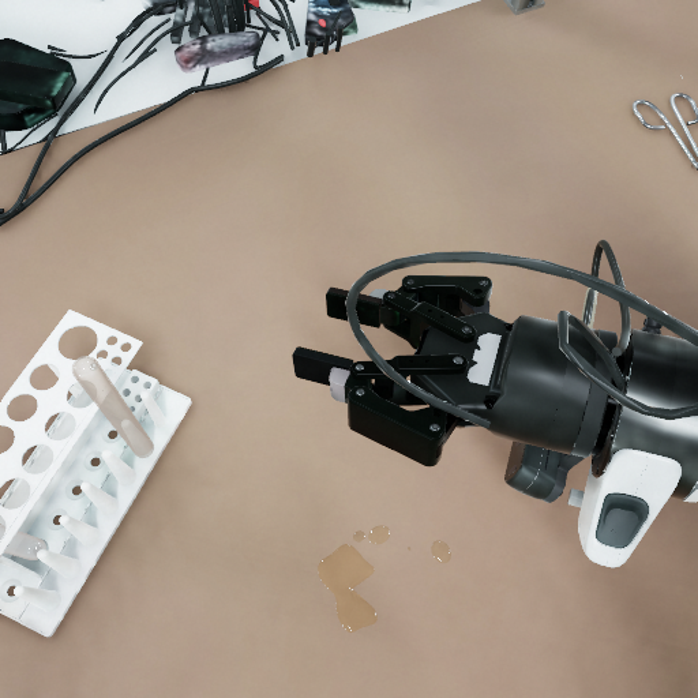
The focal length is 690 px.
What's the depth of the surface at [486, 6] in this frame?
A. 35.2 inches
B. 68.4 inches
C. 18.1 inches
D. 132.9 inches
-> A. 35.2 inches
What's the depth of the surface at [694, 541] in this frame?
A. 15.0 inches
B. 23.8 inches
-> B. 23.8 inches
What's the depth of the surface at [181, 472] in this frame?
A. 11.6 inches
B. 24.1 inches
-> B. 24.1 inches
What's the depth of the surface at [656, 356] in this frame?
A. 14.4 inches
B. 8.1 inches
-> A. 14.4 inches
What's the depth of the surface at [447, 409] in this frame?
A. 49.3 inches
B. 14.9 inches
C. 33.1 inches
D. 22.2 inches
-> B. 14.9 inches
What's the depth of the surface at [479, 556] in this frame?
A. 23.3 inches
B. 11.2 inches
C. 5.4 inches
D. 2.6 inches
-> A. 23.3 inches
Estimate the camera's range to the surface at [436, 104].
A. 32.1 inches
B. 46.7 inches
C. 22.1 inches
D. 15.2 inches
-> A. 32.1 inches
